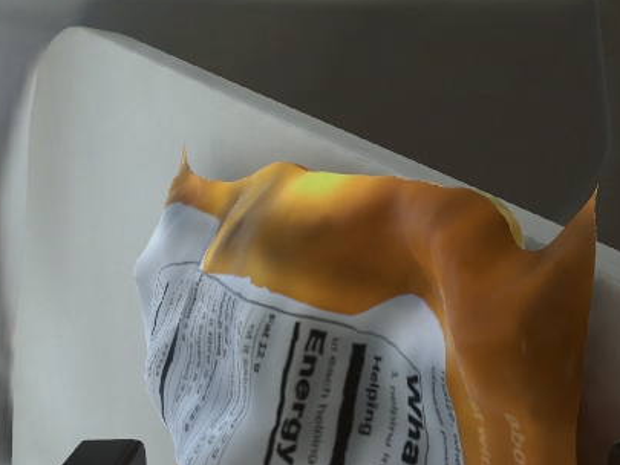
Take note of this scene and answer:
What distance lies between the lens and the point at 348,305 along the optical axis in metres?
0.160

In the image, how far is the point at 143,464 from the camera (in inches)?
4.54

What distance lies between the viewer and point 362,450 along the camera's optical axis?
0.156 metres

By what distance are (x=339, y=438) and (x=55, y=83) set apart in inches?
9.36

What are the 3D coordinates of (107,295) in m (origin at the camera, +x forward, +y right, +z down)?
(0.324, -0.062, 0.020)

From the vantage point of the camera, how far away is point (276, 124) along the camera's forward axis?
8.64 inches

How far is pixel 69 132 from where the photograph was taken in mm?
350

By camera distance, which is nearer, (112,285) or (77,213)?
(112,285)

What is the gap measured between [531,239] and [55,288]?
0.256 meters

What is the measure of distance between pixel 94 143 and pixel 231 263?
0.158 meters

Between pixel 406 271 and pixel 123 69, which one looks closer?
pixel 406 271

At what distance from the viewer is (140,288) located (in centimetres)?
22.6

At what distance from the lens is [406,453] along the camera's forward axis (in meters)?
0.150

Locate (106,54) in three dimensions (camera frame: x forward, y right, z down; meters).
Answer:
(0.313, -0.061, -0.053)

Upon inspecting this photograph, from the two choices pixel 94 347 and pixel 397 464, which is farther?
pixel 94 347

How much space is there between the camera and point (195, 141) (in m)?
0.258

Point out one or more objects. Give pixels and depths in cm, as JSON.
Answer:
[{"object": "orange snack bag", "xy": [313, 341], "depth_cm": 16.1}]
